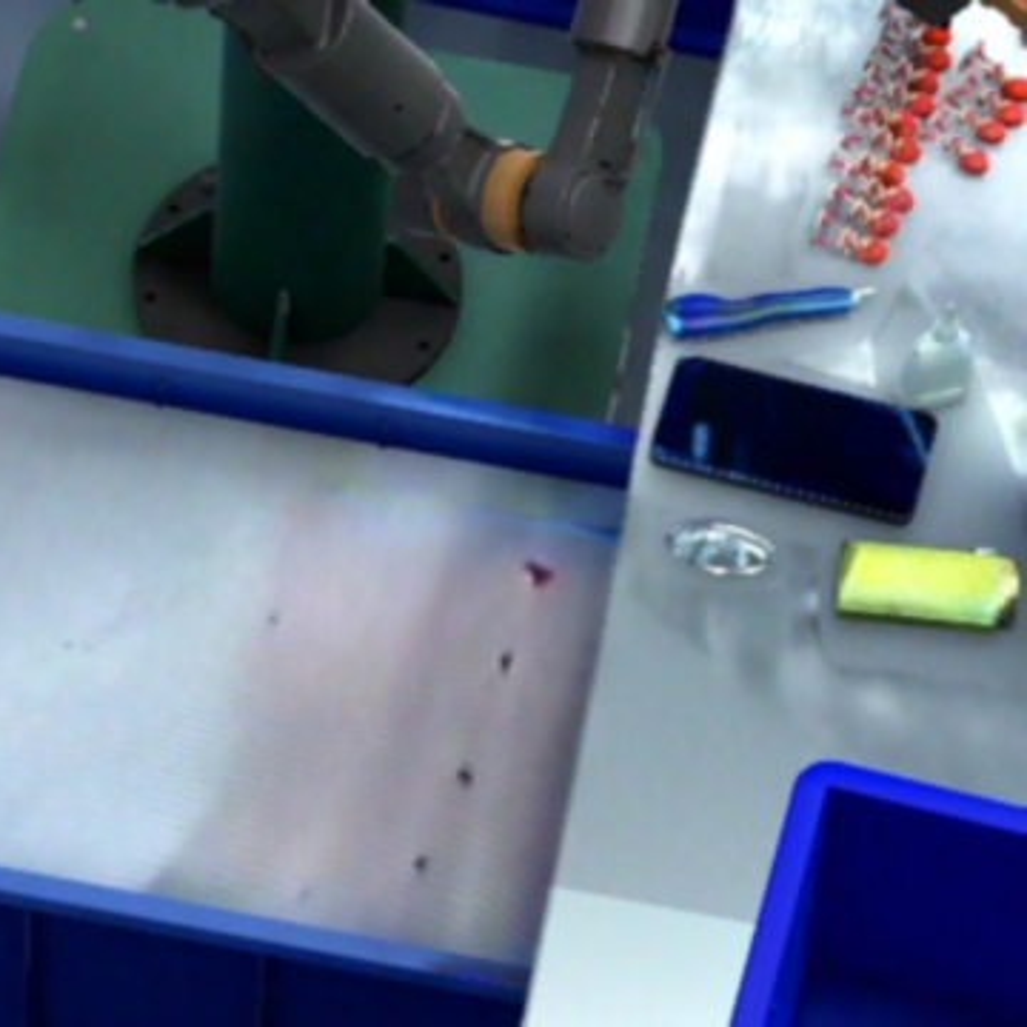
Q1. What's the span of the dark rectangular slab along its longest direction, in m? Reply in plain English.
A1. Somewhere around 0.2 metres.

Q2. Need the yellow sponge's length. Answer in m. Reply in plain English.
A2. 0.1 metres end to end.

